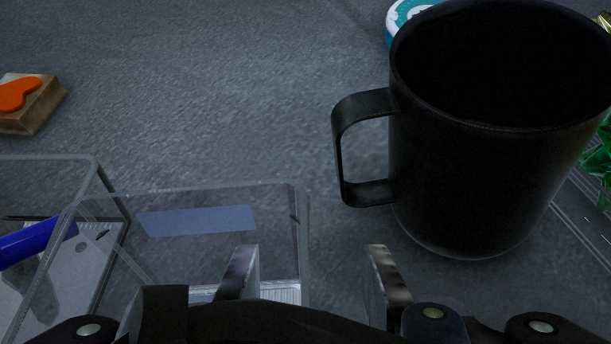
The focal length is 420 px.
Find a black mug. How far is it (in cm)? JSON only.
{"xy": [520, 104], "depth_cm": 21.3}
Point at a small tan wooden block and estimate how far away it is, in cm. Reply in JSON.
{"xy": [25, 103], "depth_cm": 31.8}
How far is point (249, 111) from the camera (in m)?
0.314
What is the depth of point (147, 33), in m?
0.396
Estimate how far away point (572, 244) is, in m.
0.221
